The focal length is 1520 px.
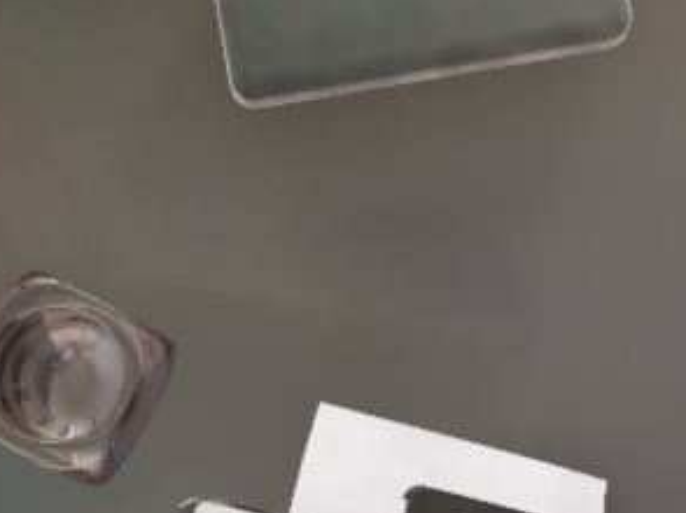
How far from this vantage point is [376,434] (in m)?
0.572

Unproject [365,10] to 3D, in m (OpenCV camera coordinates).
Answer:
(0.008, -0.093, 0.573)

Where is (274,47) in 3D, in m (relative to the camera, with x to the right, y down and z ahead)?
(-0.026, -0.079, 0.571)

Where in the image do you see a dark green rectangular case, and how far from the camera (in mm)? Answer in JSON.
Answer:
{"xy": [348, 12], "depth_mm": 573}

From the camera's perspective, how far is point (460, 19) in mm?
572

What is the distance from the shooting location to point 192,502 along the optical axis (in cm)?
45.2

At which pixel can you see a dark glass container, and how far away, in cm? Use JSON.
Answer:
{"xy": [45, 406], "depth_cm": 57.0}

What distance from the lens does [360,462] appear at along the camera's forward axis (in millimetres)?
570

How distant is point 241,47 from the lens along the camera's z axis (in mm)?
572

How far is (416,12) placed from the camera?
1.879 feet

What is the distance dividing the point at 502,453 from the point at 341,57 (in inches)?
6.33

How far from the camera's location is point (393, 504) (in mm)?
567

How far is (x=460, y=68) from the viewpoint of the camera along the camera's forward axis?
58.3cm
